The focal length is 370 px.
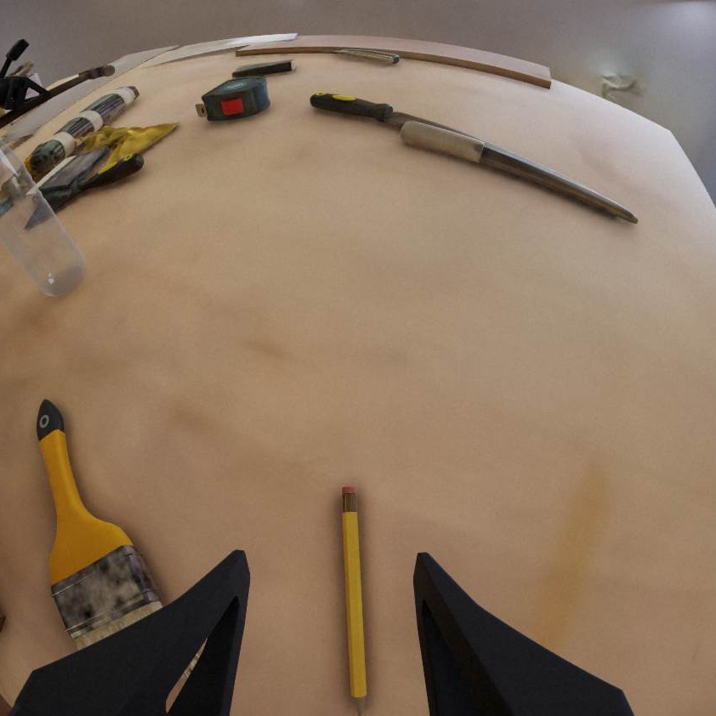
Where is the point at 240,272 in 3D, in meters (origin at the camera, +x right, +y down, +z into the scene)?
(-0.092, -0.066, 0.272)

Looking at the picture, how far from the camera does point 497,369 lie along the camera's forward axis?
229mm

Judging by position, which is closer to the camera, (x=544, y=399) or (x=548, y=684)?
(x=548, y=684)

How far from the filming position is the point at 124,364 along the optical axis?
0.762 feet

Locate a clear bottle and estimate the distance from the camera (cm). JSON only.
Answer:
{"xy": [37, 251], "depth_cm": 21.6}

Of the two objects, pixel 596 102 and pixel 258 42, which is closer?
pixel 596 102

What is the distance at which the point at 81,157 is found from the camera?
395mm

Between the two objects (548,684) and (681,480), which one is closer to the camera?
(548,684)

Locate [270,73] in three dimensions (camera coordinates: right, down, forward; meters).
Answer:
(-0.158, -0.525, 0.524)

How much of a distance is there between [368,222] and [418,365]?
0.460 ft

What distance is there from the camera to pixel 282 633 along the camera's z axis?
0.15 m

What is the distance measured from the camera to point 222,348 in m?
0.24

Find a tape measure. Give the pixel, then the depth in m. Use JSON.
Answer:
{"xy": [238, 93], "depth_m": 0.385}

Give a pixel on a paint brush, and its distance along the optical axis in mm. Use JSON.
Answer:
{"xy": [97, 556], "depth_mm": 152}

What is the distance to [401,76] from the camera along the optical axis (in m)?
0.50

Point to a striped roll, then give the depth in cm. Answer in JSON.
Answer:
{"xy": [101, 113], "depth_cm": 45.1}

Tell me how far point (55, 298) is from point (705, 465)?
580 millimetres

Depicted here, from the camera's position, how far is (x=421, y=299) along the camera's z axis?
10.11 inches

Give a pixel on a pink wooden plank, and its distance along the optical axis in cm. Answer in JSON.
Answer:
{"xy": [479, 64], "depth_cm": 53.1}

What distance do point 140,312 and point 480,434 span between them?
0.859 ft

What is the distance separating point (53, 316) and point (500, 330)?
1.250 ft

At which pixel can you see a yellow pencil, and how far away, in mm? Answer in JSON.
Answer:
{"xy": [352, 615], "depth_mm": 153}

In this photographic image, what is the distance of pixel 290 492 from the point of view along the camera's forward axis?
19.3 cm
